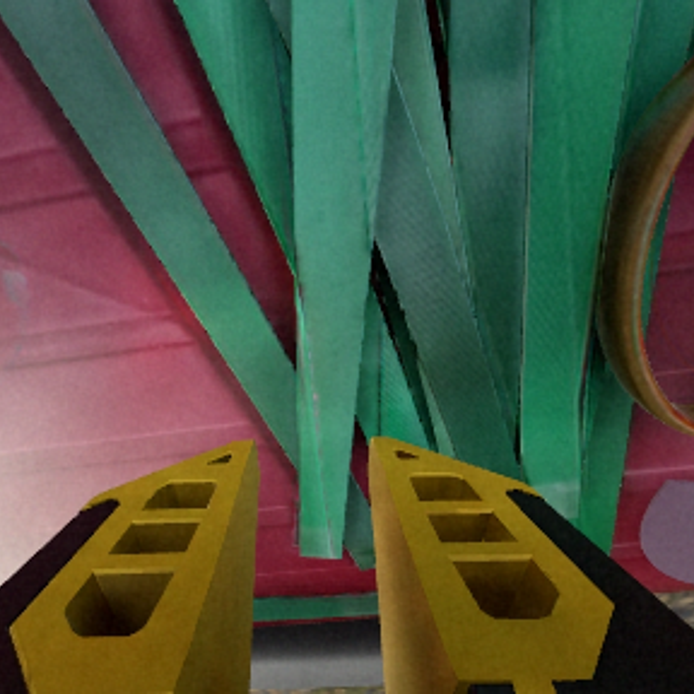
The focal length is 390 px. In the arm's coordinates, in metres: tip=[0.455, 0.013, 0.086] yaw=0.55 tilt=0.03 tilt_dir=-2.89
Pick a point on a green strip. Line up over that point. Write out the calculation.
Green strip: pixel (333, 169)
Going straight down, the gripper lands at: (314, 420)
Offset right in the picture ≈ 0.004 m
Offset up in the picture ≈ 0.063 m
Picture right, in the arm's axes = (cos(yaw), sin(yaw)) = (cos(0.55), sin(0.55)) = (0.853, 0.523)
Picture up, in the arm's axes = (-sin(yaw), cos(yaw)) = (-0.523, 0.853)
Move = offset right × picture right + offset up × picture up = 0.004 × (0.853, 0.523) + 0.063 × (-0.523, 0.853) = (-0.030, 0.056) m
New position = tip + move = (0.455, 0.013) + (-0.030, 0.056) = (0.425, 0.069) m
Length of the move = √((-0.030)² + 0.056²) = 0.064 m
Lined up to begin with (within 0.02 m)? 0.064 ≥ 0.02, so no
